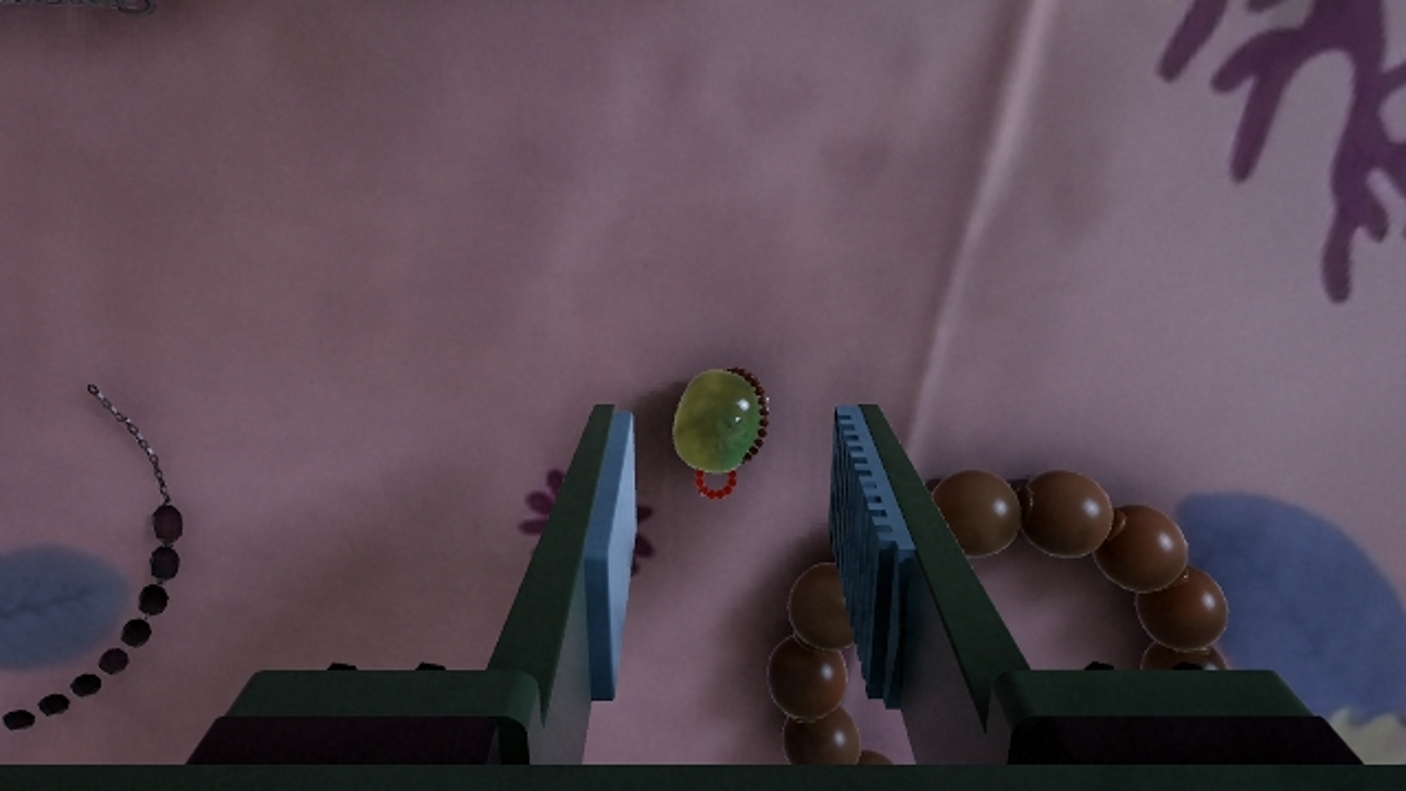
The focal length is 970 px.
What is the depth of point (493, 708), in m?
0.081
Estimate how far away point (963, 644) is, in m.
0.100
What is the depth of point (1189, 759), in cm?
7.5
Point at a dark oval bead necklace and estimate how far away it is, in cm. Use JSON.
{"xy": [152, 607], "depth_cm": 19.3}
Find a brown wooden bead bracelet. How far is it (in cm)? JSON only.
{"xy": [1163, 581], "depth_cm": 17.9}
